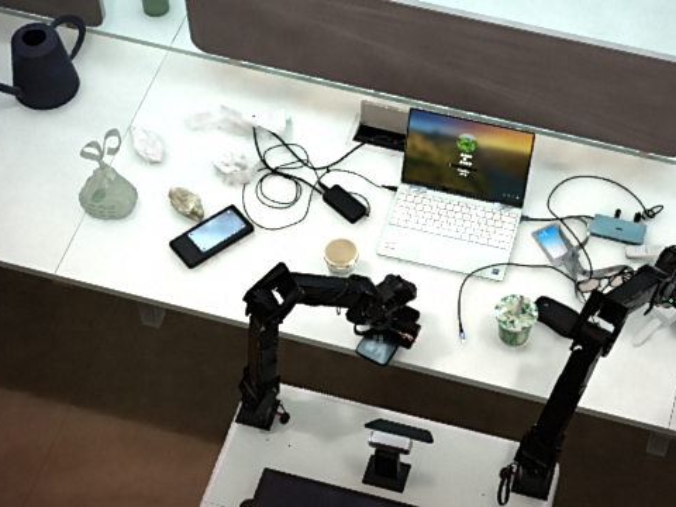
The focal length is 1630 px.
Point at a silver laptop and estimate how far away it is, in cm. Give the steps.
Location: (452, 159)
Endpoints: (441, 268), (474, 119)
Size in the image = sqrt((474 - 441)^2 + (268 - 119)^2) = 153 px
Actual size: about 35.0 cm
Depth = focal length * actual size / size in the image = 1630 * 35.0 / 153 = 372.9 cm
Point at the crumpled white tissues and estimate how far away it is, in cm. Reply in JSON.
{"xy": [237, 124], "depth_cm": 392.4}
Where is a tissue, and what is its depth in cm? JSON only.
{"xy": [151, 147], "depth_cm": 388.6}
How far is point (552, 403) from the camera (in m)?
3.281
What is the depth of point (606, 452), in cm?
428.6
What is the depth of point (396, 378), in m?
4.414
